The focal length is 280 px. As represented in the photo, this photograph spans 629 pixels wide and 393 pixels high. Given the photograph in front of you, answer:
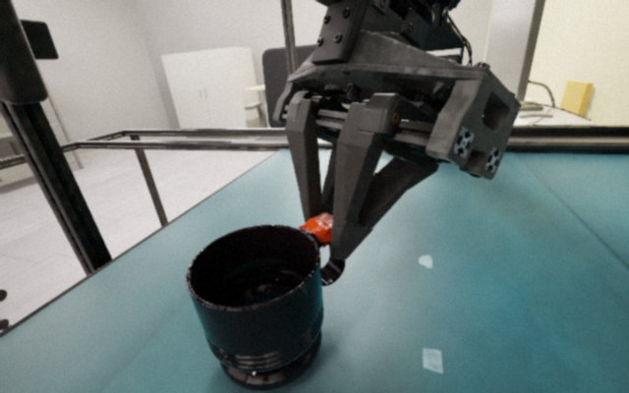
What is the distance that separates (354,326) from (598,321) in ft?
0.533

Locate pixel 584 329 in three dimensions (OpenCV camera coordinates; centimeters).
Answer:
(17.7, 8.7, 18.5)

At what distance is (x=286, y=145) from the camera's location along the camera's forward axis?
2.093 ft

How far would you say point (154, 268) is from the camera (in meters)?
0.280

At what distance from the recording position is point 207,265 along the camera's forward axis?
174 mm

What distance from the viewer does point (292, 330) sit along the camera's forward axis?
0.142m

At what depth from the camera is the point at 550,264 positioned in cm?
24.2

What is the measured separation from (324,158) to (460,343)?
0.424 m

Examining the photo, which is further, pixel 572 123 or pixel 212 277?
pixel 572 123

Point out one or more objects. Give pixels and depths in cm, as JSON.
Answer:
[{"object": "black container", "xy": [270, 285], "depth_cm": 19.7}]

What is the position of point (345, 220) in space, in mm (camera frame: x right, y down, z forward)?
(17, 13, 156)

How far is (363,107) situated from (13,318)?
1.831 metres

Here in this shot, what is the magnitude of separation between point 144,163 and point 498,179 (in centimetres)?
107.7

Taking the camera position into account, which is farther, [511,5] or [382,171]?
[511,5]

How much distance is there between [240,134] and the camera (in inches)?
32.88

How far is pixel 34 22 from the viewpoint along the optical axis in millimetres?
238

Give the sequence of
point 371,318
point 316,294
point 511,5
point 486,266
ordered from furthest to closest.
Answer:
point 511,5, point 486,266, point 371,318, point 316,294

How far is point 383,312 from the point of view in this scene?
209mm
